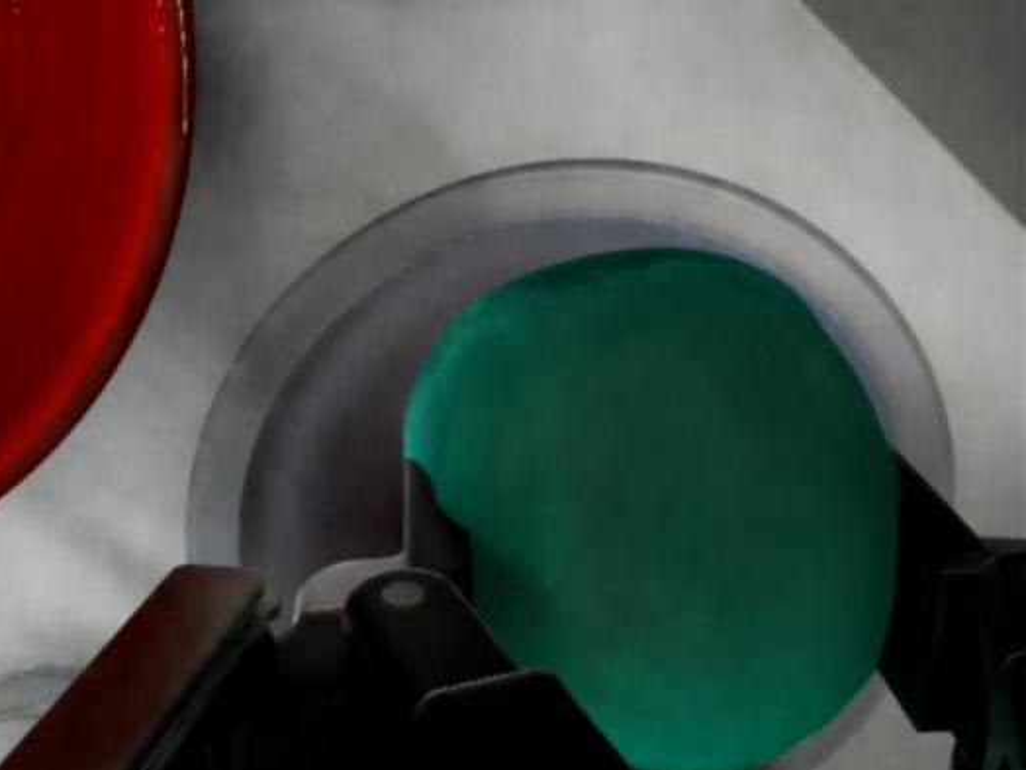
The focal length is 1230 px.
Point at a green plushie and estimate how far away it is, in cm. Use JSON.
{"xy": [629, 461], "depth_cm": 13.0}
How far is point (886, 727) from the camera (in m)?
0.28
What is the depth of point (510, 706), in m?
0.10
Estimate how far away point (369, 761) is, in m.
0.12
